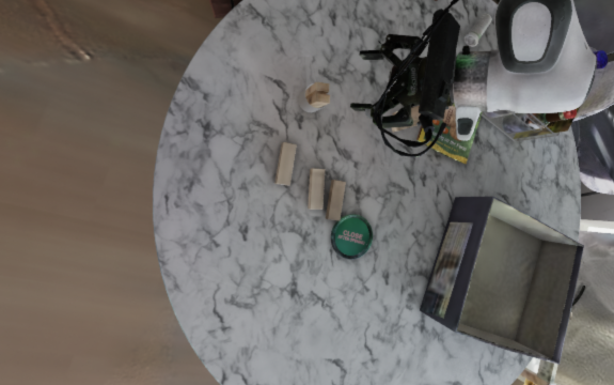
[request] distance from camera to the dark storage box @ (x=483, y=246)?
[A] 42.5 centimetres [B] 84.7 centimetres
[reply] B
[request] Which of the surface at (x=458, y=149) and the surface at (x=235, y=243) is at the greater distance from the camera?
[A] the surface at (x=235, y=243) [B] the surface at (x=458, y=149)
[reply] B
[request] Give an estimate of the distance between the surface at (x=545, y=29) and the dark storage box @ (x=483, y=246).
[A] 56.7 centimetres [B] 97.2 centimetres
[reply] A
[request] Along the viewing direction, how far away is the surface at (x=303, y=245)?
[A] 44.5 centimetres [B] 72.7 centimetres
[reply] B
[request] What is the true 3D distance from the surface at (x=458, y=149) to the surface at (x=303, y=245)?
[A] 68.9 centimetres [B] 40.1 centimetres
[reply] B
